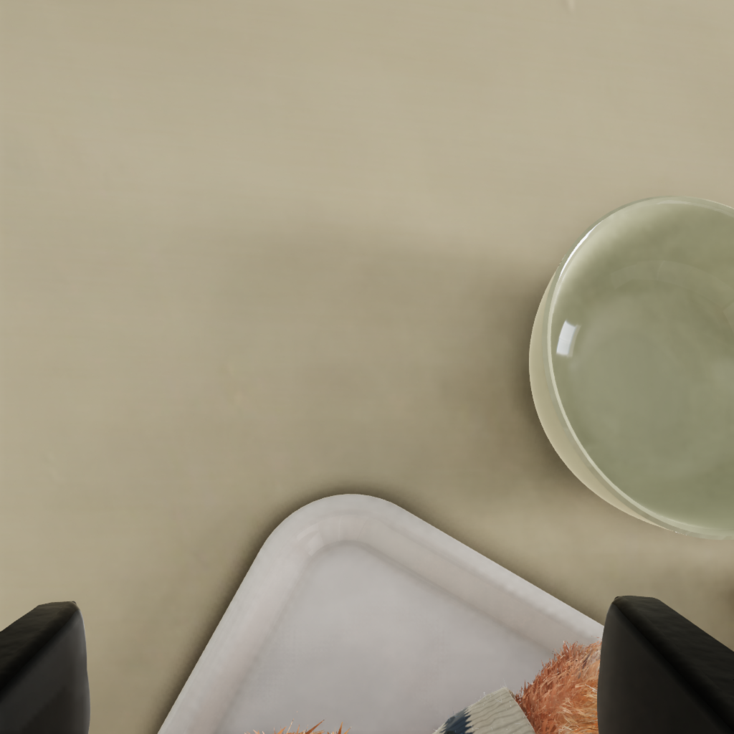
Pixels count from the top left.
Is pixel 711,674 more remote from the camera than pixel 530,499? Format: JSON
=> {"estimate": false}
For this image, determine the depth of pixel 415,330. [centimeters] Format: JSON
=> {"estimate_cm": 33.5}
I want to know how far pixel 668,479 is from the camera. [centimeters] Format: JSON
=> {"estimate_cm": 33.1}
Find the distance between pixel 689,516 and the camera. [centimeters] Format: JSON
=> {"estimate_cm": 30.8}
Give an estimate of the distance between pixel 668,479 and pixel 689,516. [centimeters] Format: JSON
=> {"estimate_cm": 2.5}
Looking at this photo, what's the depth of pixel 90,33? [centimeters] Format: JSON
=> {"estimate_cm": 33.0}
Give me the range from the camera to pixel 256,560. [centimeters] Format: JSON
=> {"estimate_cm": 28.9}
